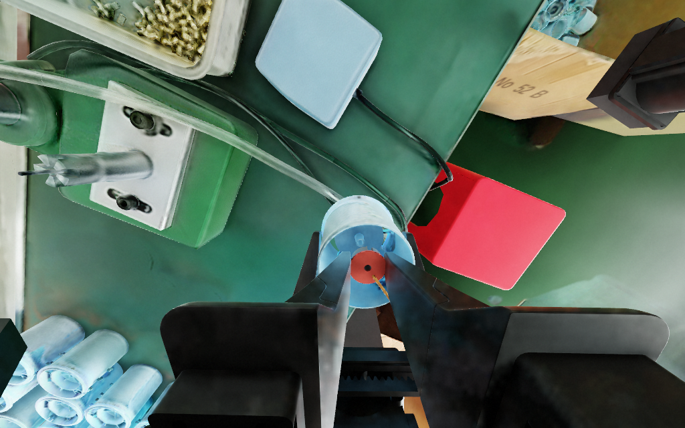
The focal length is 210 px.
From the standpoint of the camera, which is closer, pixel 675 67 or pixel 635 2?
pixel 675 67

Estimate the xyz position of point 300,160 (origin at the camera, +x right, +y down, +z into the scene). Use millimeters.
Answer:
(-42, -53, 205)

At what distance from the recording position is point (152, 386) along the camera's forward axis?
300 mm

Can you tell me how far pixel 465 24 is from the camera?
0.603ft

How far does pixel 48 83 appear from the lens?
0.444 feet

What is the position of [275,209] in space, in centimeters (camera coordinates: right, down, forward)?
(-7.7, -0.5, 23.6)

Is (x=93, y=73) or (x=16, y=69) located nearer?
(x=16, y=69)

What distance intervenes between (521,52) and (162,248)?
0.76 meters

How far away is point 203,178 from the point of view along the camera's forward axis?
17.9cm

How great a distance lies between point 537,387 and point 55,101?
1.033ft

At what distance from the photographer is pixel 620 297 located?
1.13 metres

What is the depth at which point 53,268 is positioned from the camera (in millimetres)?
260

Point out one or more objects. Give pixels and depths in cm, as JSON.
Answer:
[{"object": "light blue housing", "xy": [95, 363], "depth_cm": 25.8}, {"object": "light blue box", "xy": [323, 68], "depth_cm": 16.9}, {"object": "hose", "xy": [141, 105], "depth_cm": 14.3}, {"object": "red stool", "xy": [475, 239], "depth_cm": 52.9}]

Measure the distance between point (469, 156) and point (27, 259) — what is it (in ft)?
3.93

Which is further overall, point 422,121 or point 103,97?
point 422,121

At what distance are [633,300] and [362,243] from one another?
1.94 meters

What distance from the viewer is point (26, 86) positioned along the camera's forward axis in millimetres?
153

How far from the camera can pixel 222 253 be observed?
9.97 inches
